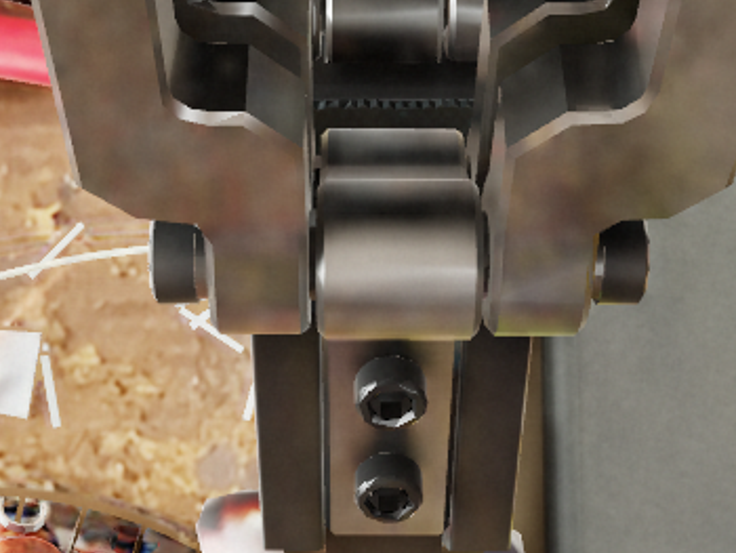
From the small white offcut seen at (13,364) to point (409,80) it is 24.7 centimeters.
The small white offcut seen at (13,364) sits 35.4 centimeters from the camera.
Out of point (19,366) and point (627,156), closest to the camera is point (627,156).
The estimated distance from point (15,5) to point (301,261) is 28.9 centimeters.
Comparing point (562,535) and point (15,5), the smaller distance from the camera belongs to point (15,5).
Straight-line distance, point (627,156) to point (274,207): 2.0 centimeters.
